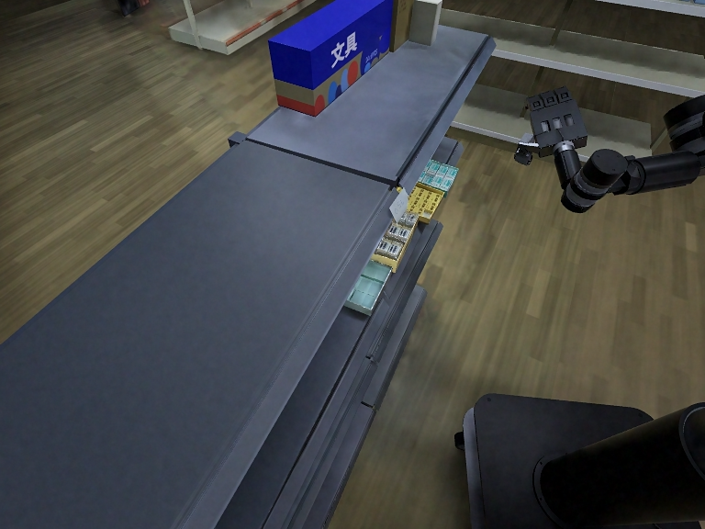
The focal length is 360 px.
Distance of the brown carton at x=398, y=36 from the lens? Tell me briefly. Close to 34.7 in.
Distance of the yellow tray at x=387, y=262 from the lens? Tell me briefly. Close to 33.6 in.
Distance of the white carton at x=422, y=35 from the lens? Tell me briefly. Close to 35.7 in.
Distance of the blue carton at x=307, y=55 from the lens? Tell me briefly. Close to 24.5 in.
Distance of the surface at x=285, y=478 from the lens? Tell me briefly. Close to 24.0 in.
